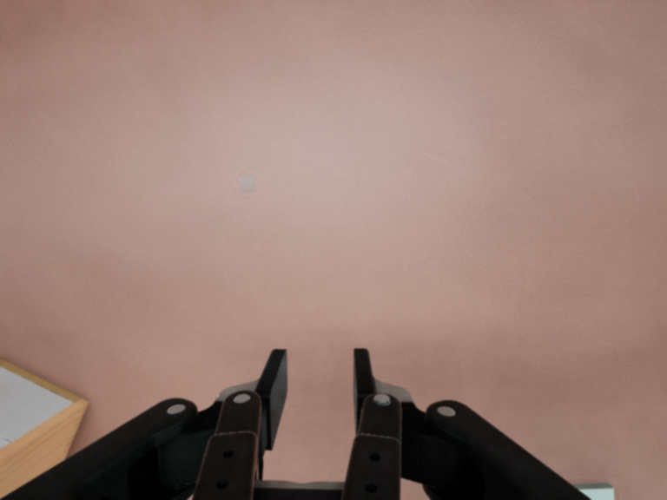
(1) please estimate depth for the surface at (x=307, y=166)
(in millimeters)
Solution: 507 mm
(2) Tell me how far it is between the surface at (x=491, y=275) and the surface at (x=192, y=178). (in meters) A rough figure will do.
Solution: 0.44 m
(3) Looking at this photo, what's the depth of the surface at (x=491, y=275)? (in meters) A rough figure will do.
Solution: 0.50 m
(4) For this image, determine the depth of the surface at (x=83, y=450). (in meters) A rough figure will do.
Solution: 0.09 m
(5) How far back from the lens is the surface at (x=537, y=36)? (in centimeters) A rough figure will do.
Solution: 48 cm
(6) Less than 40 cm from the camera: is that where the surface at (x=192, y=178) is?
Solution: nope
